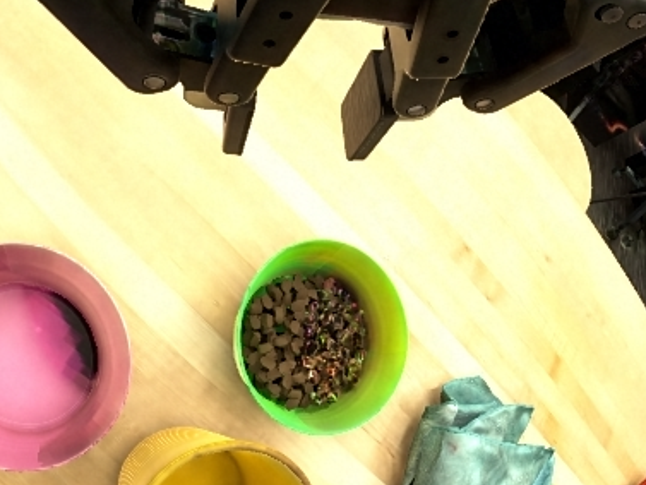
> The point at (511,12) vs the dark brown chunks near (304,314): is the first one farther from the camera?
nope
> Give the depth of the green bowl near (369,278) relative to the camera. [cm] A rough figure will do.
34 cm
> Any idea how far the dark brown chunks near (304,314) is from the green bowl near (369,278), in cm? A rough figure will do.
5 cm
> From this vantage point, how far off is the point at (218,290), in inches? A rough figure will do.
13 in
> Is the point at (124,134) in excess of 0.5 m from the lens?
nope
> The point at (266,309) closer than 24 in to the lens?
yep
